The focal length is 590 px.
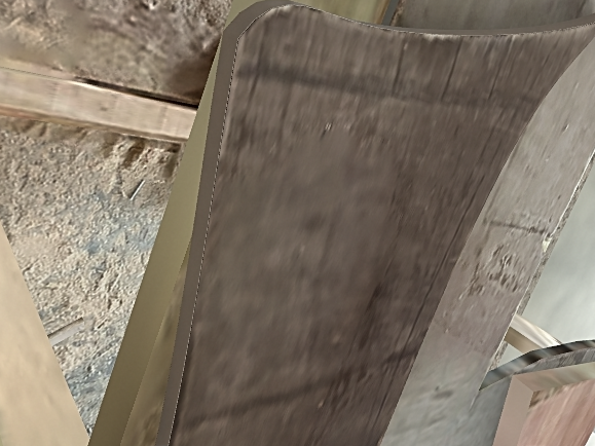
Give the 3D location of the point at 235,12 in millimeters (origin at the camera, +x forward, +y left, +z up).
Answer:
(187, 20, 68)

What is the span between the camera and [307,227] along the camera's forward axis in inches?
8.17

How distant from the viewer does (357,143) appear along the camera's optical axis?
7.95 inches

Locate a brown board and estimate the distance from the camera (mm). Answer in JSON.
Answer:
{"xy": [394, 173], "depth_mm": 220}

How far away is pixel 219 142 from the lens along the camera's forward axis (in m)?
0.171

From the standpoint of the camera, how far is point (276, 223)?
0.650ft

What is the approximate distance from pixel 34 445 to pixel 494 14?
0.965 ft

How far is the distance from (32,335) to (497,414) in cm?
30.9

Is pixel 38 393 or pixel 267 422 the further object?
pixel 38 393

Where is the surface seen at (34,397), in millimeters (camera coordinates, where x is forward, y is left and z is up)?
(338, 141, -93)

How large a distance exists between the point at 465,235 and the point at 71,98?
2.379 feet

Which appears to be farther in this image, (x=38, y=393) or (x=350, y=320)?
(x=38, y=393)

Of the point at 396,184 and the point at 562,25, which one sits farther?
the point at 562,25

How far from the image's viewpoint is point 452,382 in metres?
0.352

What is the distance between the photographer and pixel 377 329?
26.3 centimetres

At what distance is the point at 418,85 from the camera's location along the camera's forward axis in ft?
0.676

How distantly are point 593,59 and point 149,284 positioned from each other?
0.234 metres

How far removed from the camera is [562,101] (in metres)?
0.283
